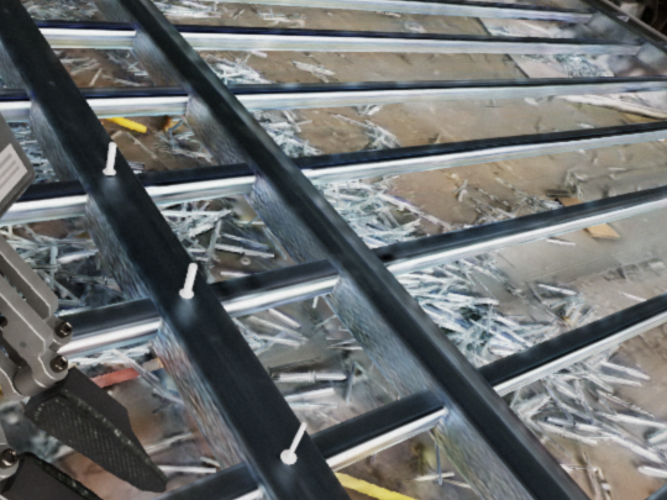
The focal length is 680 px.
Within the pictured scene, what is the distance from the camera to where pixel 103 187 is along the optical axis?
487mm

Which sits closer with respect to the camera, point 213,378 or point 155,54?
point 213,378

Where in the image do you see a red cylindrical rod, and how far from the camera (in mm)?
(105, 379), 456 mm

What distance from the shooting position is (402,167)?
26.96 inches

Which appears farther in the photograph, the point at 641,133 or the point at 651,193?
the point at 641,133

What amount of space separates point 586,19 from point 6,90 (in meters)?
1.179

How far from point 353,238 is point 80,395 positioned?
1.064ft

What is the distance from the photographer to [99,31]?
0.687 m

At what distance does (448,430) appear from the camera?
1.444 ft

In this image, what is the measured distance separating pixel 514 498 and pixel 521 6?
1060 mm

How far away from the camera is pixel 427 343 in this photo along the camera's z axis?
0.468 meters

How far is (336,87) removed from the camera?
754 mm

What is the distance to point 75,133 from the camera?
1.722 ft

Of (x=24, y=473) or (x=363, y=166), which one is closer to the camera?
(x=24, y=473)

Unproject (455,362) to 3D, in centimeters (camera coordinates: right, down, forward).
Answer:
(8.2, 7.6, 46.3)

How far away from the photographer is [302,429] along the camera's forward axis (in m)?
0.347

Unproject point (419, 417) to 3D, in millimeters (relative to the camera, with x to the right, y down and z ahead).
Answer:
(54, 105, 427)

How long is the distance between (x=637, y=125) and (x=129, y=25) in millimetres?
687
